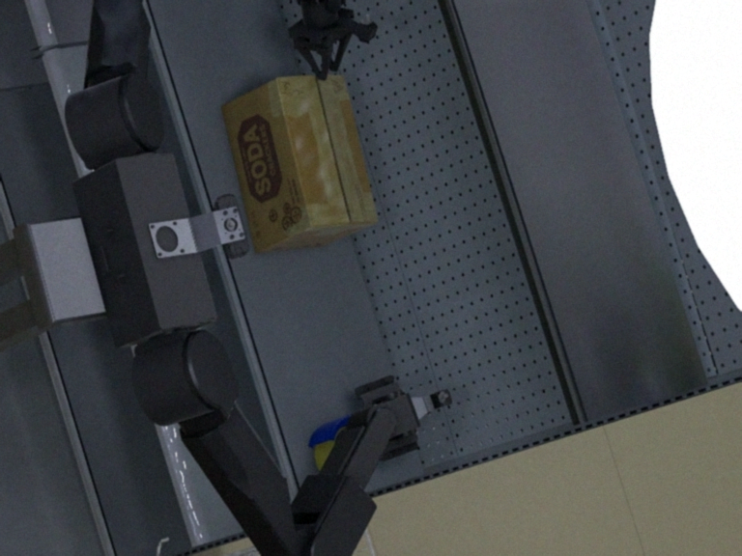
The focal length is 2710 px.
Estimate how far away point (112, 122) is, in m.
3.982
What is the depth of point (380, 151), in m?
4.680
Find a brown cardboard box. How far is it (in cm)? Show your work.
Position in the image: (291, 115)
Opposite edges: (279, 77), (319, 247)
Size in the image = √((319 - 279)² + (247 - 77)²) = 175 px
Physical size ≈ 30.4 cm
Depth = focal length · physical size / size in the image = 2710 · 30.4 / 175 = 470.8 cm
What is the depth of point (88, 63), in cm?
408.8
